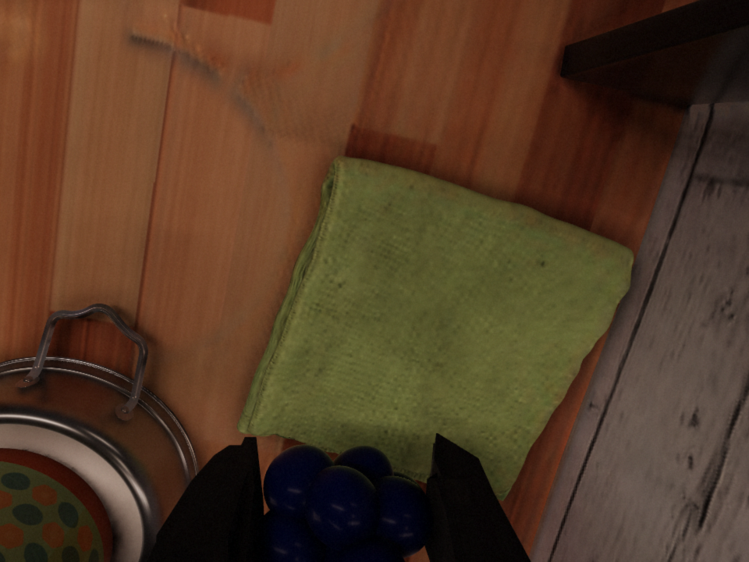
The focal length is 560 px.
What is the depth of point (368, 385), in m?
0.193
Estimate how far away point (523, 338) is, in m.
0.192
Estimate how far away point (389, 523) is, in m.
0.121
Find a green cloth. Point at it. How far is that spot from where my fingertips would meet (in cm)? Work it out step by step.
Where the fingertips would meet: at (345, 476), depth ≈ 14.2 cm
Green cloth: at (493, 312), depth ≈ 18.9 cm
Ahead = object depth - fingertip depth = 18.9 - 14.2 = 4.7 cm
Right of the fingertips ≈ 4.9 cm
Down from the fingertips ≈ -3.9 cm
Straight-line distance = √(ahead² + right² + down²) = √(4.7² + 4.9² + (-3.9)²) = 7.8 cm
